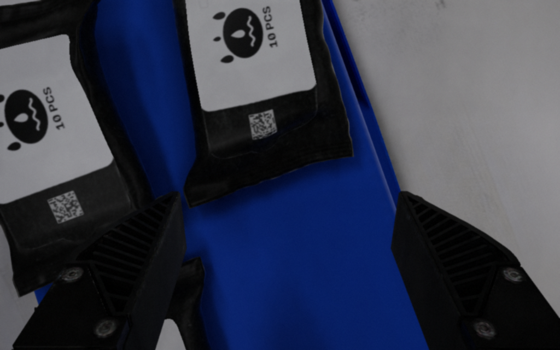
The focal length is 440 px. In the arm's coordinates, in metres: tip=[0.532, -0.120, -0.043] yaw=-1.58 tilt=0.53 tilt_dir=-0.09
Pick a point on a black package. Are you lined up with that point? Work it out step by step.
Black package: at (278, 55)
Spot straight below the gripper: (281, 199)
Gap right in the picture ≈ -0.003 m
Gap up in the picture ≈ 0.066 m
Picture right, in the arm's axes = (cos(yaw), sin(yaw)) = (cos(-1.58), sin(-1.58)) = (-0.009, -1.000)
Picture up, in the arm's axes = (-sin(yaw), cos(yaw)) = (1.000, -0.009)
Move = gap right × picture right + gap up × picture up = -0.003 × (-0.009, -1.000) + 0.066 × (1.000, -0.009) = (0.066, 0.002) m
Goal = tip + move = (0.532, -0.120) + (0.066, 0.002) = (0.598, -0.118) m
Distance to move = √(0.066² + 0.002²) = 0.066 m
Lined up (within 0.02 m)? 0.066 ≥ 0.02, so no
